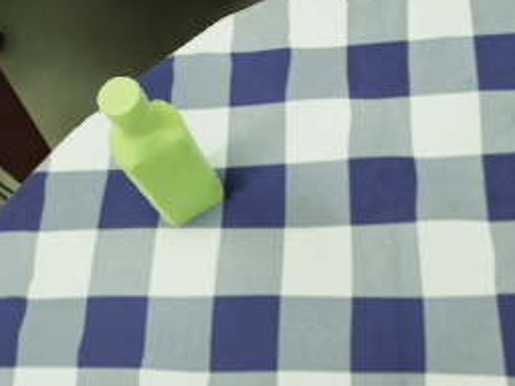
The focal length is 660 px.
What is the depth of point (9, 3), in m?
1.557
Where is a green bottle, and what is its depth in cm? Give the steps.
Location: (182, 172)
Opposite edges: (120, 167), (187, 127)
Apparent size = √((187 - 120)² + (167 - 127)²) = 78 px
Real size ≈ 4.1 cm
Distance = focal length × real size / apparent size = 660 × 4.1 / 78 = 34.7 cm
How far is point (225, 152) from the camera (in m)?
0.430
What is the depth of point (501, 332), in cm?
35.6
